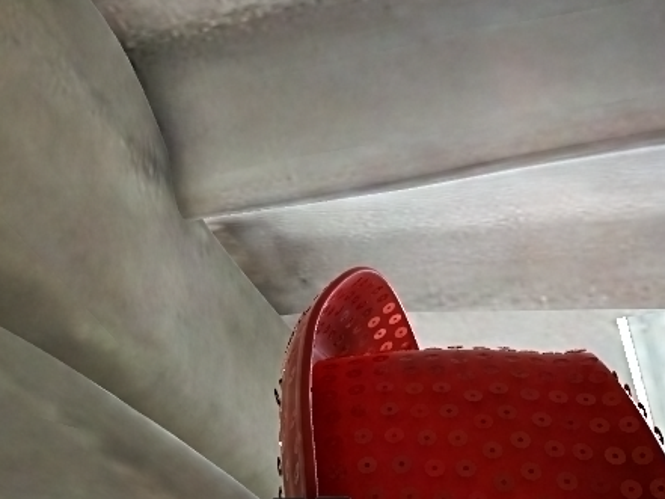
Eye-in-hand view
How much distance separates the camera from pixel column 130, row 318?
357 millimetres

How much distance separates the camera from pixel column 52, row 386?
282 millimetres

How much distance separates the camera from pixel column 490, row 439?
230 millimetres

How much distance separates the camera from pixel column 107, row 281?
341 millimetres

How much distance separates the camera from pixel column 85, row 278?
330 millimetres

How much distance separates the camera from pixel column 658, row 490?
218 millimetres

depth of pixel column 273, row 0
363 millimetres

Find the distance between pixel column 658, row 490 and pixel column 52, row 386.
172 millimetres

